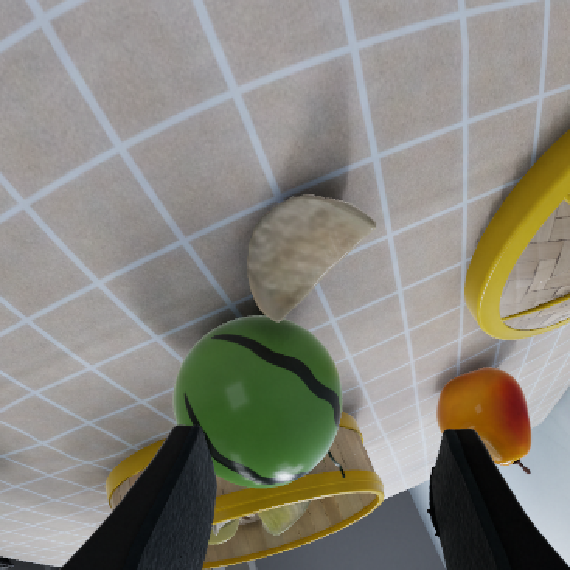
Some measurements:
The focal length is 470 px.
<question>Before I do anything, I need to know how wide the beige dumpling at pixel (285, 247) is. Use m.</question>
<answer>Just about 0.03 m.</answer>
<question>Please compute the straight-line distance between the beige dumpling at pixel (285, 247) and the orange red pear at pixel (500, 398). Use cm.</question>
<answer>Just about 26 cm.</answer>
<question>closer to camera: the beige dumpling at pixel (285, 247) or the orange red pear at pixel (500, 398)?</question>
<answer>The beige dumpling, I think.</answer>
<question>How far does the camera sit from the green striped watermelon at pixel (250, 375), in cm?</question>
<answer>That's 17 cm.</answer>
